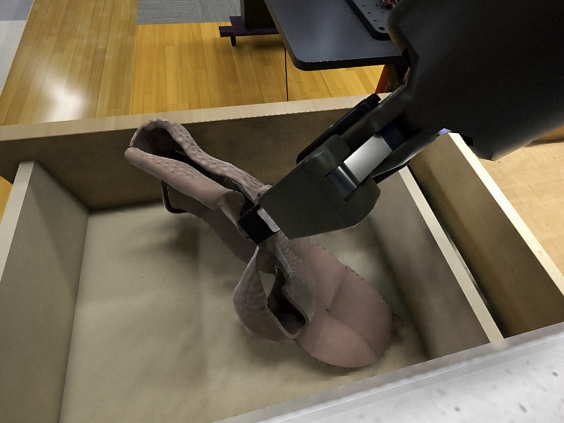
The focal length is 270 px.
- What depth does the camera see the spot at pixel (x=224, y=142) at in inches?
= 11.3
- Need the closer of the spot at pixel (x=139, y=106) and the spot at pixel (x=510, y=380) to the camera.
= spot at pixel (x=510, y=380)
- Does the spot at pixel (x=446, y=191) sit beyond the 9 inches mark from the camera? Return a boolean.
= True
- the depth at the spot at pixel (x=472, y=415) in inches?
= 4.7
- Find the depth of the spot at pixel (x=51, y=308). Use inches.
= 9.6
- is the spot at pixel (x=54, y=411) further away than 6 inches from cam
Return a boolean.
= True
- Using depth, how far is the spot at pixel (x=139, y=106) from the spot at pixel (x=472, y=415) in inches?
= 65.2
